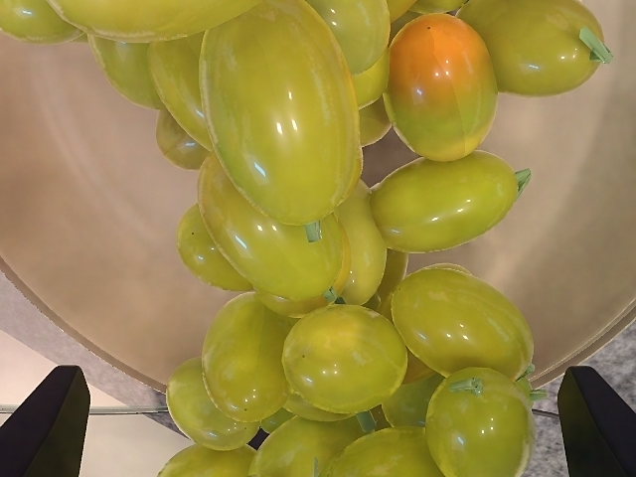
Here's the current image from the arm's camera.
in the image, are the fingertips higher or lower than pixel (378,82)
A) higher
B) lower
B
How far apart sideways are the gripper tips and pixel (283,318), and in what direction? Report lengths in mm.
8 millimeters left.
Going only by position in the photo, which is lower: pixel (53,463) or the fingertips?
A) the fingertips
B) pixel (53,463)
B
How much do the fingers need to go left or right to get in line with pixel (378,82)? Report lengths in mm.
10 millimeters right.
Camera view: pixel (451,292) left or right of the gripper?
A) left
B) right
B
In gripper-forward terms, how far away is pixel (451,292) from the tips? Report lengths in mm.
15 millimeters.
